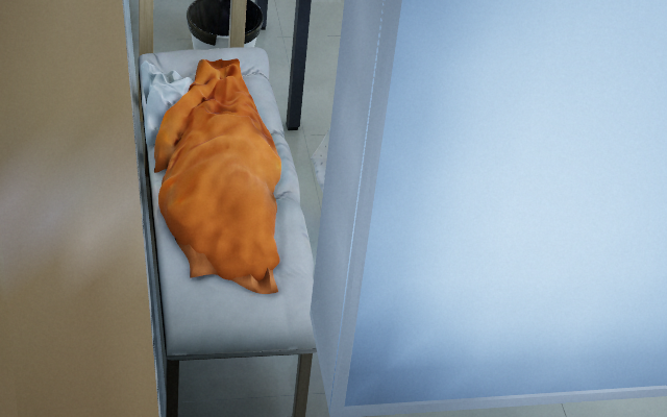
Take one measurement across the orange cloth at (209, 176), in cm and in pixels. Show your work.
Real size ≈ 33.5 cm
Opposite edges: (164, 176), (280, 176)
Size in pixels = 280 - 164 = 116 px
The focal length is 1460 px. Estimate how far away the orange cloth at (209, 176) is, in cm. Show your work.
Depth = focal length × real size / size in pixels = 1460 × 33.5 / 116 = 421.6 cm
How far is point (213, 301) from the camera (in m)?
3.870
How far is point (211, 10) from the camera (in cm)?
537.4
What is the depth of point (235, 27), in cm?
498.5
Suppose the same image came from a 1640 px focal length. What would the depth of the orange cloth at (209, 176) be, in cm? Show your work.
Depth = focal length × real size / size in pixels = 1640 × 33.5 / 116 = 473.6 cm
